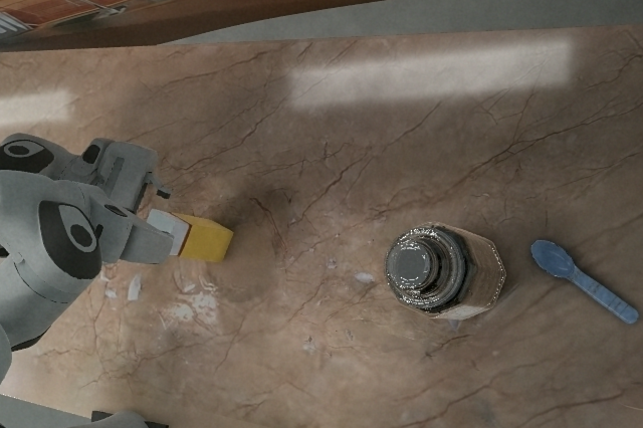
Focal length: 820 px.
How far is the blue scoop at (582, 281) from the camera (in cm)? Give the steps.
True span ≈ 14.7 cm
Opposite edges: (532, 243), (635, 321)
Span in pixels = √((635 - 532)² + (321 - 243)²) = 129 px
Depth = focal length · true span / span in pixels = 820 · 14.7 / 129 = 93.4 cm
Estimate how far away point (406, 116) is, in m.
1.173
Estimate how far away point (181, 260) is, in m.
1.373
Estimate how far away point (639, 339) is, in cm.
95.3
